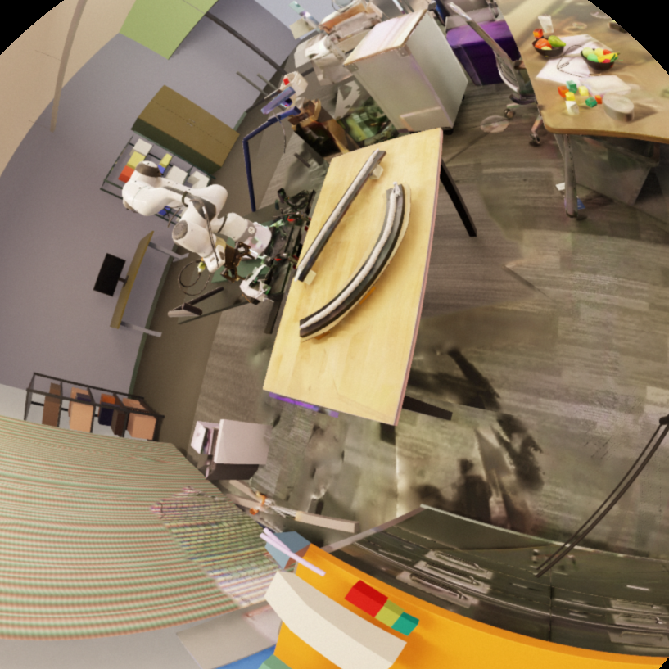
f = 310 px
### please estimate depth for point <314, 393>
1.048 m

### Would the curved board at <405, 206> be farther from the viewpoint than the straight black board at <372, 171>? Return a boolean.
false

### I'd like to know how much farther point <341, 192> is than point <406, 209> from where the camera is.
0.331 m

